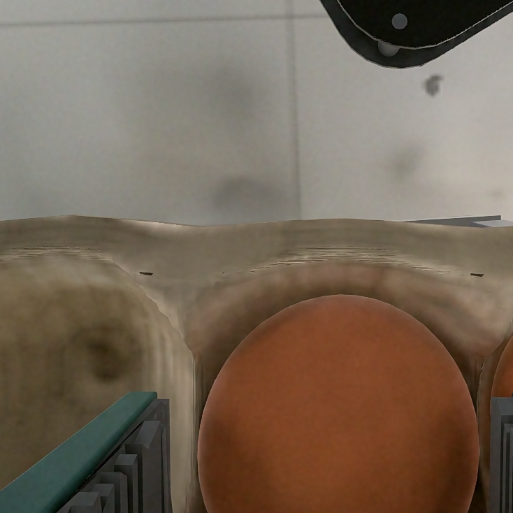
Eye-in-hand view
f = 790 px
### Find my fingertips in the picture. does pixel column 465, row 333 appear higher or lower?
higher

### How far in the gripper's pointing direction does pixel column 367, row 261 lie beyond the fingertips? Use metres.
0.026 m

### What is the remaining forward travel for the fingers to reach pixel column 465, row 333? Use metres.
0.021 m

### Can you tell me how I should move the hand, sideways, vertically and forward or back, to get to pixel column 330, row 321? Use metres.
0.001 m to the left, then 0.021 m up, then 0.011 m forward

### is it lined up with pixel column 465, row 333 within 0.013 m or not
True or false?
false

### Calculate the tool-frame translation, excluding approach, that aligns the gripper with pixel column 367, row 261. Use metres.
0.005 m to the right, then 0.028 m up

